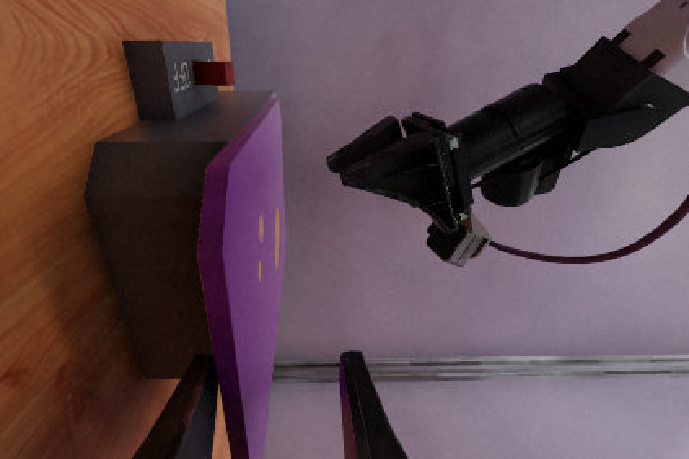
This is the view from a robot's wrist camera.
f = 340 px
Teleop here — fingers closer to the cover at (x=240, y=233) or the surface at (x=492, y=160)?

cover at (x=240, y=233)

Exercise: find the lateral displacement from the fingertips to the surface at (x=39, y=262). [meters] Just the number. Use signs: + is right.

-0.075

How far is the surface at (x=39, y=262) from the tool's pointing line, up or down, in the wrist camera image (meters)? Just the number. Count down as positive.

-0.038

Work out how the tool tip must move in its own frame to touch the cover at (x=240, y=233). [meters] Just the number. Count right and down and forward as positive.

-0.012, -0.049, 0.010

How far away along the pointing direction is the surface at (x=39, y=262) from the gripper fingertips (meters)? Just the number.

0.013

